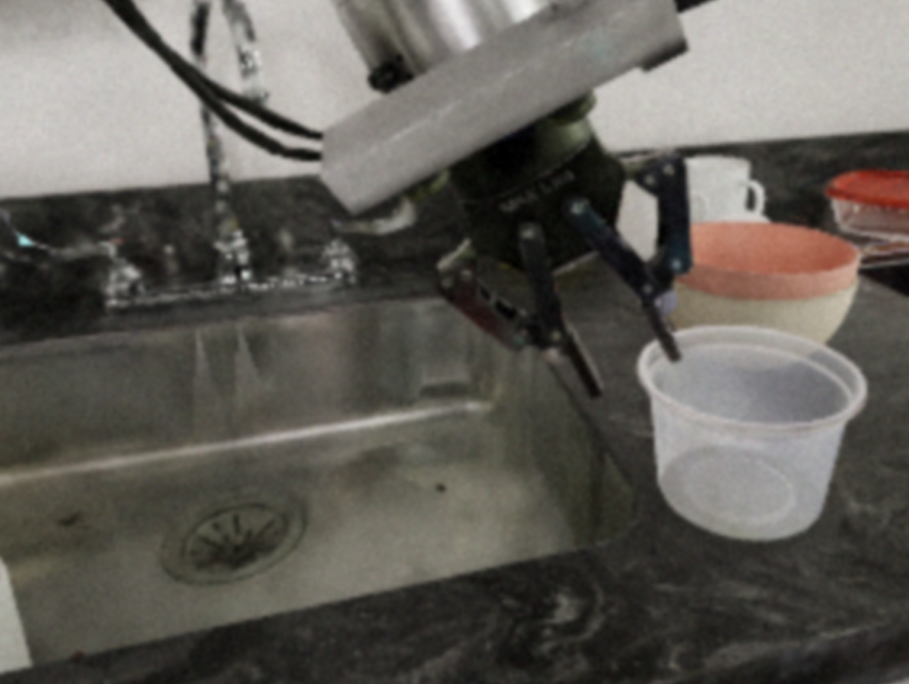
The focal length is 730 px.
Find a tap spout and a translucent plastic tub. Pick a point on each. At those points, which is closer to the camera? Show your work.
Tap spout: at (198, 37), depth: about 64.9 cm
Translucent plastic tub: at (772, 401), depth: about 44.3 cm
Depths: 44.3 < 64.9
Closer: translucent plastic tub
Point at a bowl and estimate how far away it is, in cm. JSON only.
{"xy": [717, 256], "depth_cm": 62.5}
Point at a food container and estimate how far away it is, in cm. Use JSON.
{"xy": [894, 224], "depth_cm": 83.0}
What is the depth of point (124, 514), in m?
0.640
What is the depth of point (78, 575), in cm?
57.1
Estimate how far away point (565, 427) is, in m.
0.550
